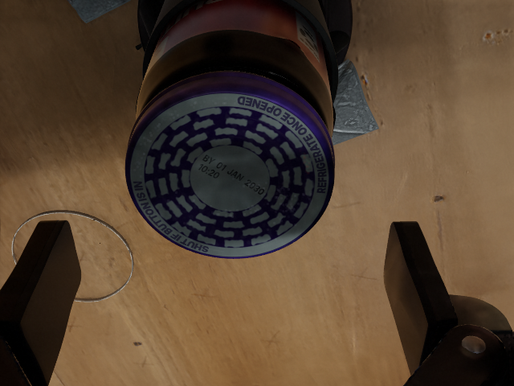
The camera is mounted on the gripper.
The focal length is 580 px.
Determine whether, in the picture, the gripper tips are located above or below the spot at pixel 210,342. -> above
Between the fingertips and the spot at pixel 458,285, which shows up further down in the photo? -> the spot at pixel 458,285
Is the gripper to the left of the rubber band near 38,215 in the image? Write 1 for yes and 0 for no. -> 0
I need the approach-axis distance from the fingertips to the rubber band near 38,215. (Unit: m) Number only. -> 0.153
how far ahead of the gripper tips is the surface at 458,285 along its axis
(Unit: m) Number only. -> 0.151
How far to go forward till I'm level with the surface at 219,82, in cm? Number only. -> 1.9
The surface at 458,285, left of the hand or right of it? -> right
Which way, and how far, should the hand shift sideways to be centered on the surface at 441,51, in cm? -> 10.1 to the right
